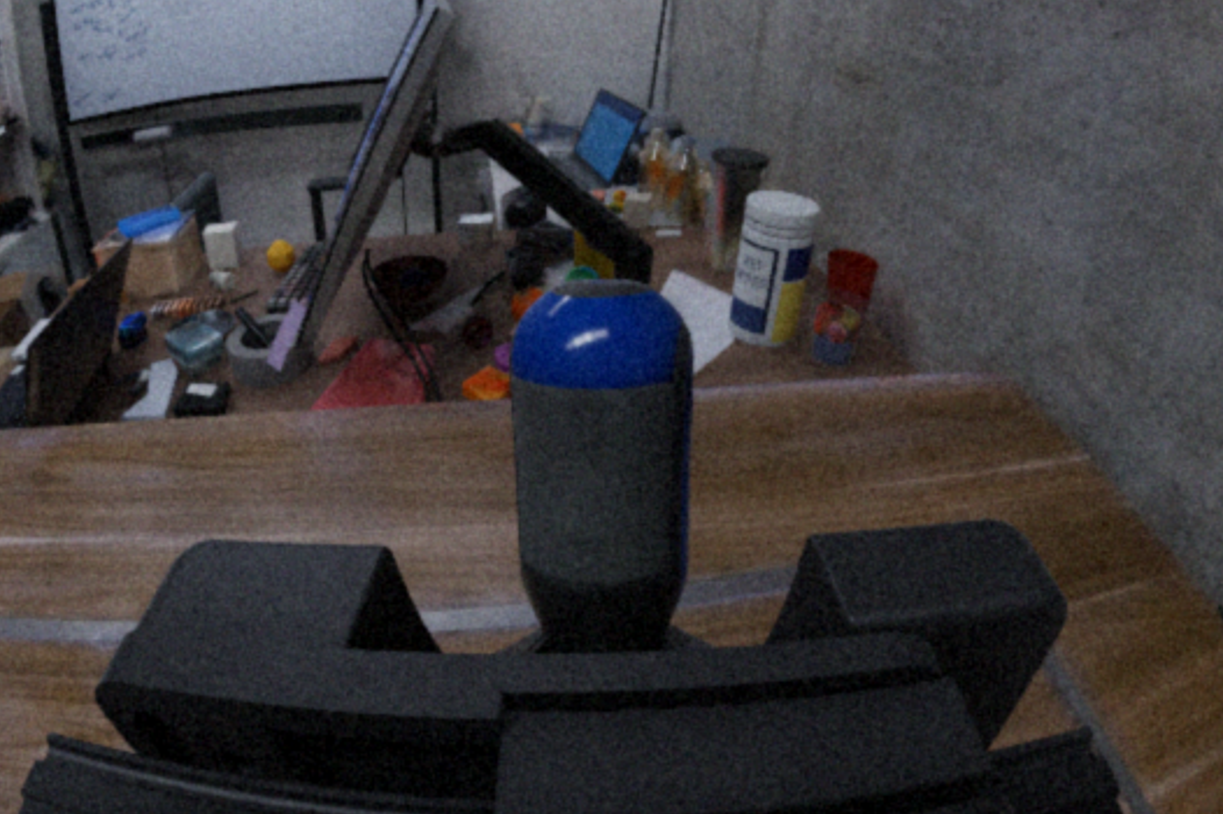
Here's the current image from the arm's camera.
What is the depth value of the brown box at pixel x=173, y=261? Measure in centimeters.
106.7 cm
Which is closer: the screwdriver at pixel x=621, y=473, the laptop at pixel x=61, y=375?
the screwdriver
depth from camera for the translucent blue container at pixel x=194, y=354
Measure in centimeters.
86.3 cm
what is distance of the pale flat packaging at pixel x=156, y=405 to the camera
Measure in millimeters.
809 mm
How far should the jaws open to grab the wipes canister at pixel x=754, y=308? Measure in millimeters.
101 mm
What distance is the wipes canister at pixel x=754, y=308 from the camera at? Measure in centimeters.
99.3 cm
